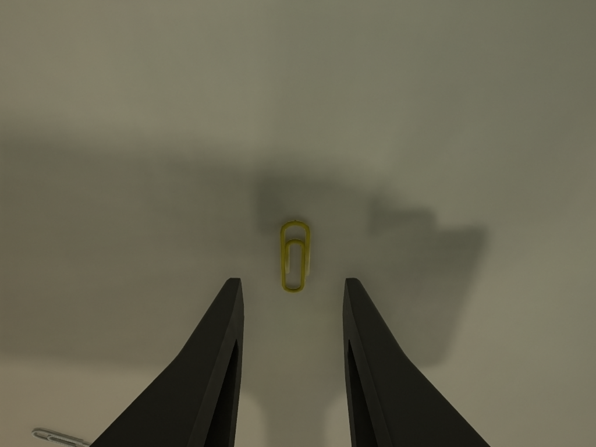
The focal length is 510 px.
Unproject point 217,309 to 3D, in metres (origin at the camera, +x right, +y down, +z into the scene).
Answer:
(-0.018, 0.019, 0.111)

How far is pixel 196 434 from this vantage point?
81 mm

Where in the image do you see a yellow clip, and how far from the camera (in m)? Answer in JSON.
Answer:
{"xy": [305, 257], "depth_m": 0.142}

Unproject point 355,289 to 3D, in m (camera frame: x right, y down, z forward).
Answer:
(0.014, 0.016, 0.120)

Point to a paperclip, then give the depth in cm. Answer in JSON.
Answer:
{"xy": [47, 432], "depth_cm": 21.8}

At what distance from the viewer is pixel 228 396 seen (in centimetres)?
11.7

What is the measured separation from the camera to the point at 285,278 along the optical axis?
0.489 feet

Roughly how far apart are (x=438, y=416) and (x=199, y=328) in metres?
0.049

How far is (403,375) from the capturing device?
0.090m

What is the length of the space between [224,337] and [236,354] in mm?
20

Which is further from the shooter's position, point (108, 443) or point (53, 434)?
point (53, 434)

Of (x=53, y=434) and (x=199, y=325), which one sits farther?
(x=53, y=434)

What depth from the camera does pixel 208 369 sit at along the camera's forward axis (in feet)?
0.300

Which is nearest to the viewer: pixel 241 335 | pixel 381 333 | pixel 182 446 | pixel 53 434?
pixel 182 446

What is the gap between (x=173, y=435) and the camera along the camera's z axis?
0.251 ft

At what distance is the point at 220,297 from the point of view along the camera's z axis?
0.116 m

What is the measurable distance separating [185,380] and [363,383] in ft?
0.113

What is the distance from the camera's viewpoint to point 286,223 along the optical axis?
134 millimetres

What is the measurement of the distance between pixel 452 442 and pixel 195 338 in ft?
0.167
